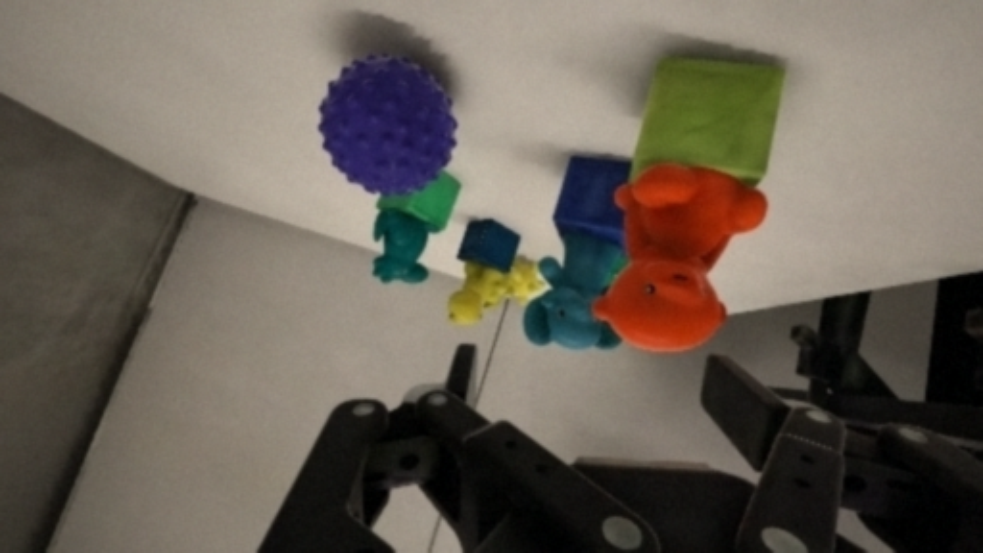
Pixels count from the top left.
How far forward is the purple spiky ball located at (392, 152), measured from the fingertips along where the gripper points? Roughly is fine. 9 cm.
How far is the light green block located at (732, 137) from the end effector fingertips? Roughly is fine. 12 cm.
Tell me how far the end effector's fingertips are from the yellow animal toy located at (484, 288). Roughly is fine. 35 cm.
How far forward along the approach axis does the dark teal animal toy located at (398, 227) sit relative to the gripper's fingertips? Roughly is fine. 22 cm.
what depth is the orange toy located at (659, 275) at
Roughly is fine. 18 cm.
tool tip to the dark blue block located at (480, 246), distance please
Roughly is fine. 34 cm.
For a straight-on approach to the orange toy located at (659, 275), what lateral and vertical repositioning does the gripper need first? Roughly is fine. Right 4 cm, then up 3 cm.
To aim straight at the dark teal animal toy located at (398, 227), how far up or down in the end effector's frame should the gripper travel? Roughly is fine. Up 2 cm.
